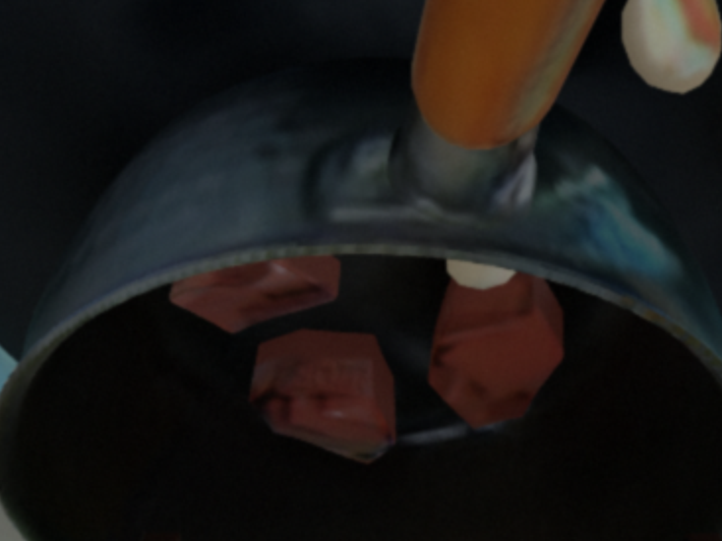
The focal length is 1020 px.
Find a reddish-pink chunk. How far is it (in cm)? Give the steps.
Location: (329, 376)
Opposite edges: (249, 389), (395, 400)
Apparent size = sqrt((395 - 249)^2 + (400 - 389)^2) = 146 px
Real size ≈ 4.8 cm
Distance from the camera = focal length * real size / apparent size = 1020 * 4.8 / 146 = 33.5 cm
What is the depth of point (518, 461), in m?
0.334
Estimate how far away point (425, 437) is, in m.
0.348
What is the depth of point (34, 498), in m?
0.258
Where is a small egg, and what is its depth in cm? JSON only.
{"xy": [663, 42], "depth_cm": 22.1}
